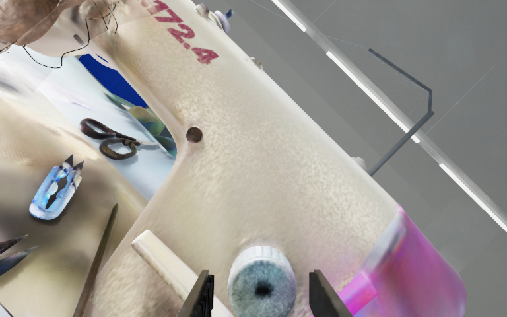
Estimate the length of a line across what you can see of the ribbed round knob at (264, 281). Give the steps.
Real size ≈ 4.0 cm
Endpoints: (228, 281), (295, 281)
Apparent size = 295 - 228 = 67 px
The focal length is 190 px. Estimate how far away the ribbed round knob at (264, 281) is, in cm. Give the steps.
Distance = focal length × real size / apparent size = 190 × 4.0 / 67 = 11.3 cm
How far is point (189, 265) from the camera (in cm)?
13.9
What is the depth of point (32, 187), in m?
0.167
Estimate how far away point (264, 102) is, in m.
0.148
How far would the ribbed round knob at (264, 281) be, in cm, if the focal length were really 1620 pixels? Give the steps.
Distance = focal length × real size / apparent size = 1620 × 4.0 / 67 = 96.7 cm
